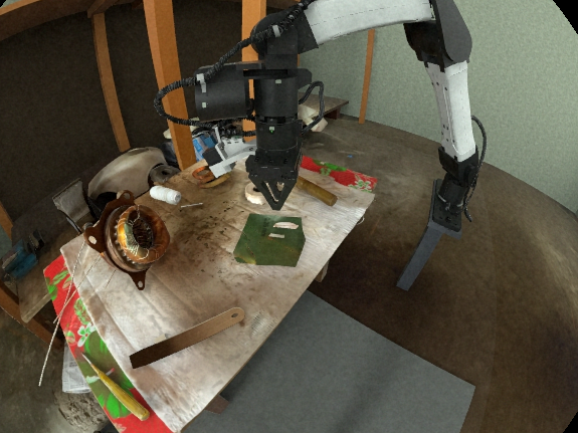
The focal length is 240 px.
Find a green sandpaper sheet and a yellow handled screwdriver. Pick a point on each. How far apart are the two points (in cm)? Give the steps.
Green sandpaper sheet: at (270, 253), depth ≈ 37.2 cm
Yellow handled screwdriver: at (125, 400), depth ≈ 18.4 cm
Gap in the image plane ≈ 22.3 cm
Depth gap = 37.2 − 18.4 = 18.8 cm
Distance = √(gap in the image plane² + depth gap²) = √(22.3² + 18.8²) = 29.2 cm
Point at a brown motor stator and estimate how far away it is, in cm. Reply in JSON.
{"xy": [129, 238], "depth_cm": 27.5}
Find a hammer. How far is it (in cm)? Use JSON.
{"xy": [324, 197], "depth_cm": 45.6}
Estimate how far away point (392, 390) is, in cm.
45.1
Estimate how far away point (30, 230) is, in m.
0.551
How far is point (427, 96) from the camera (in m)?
1.525
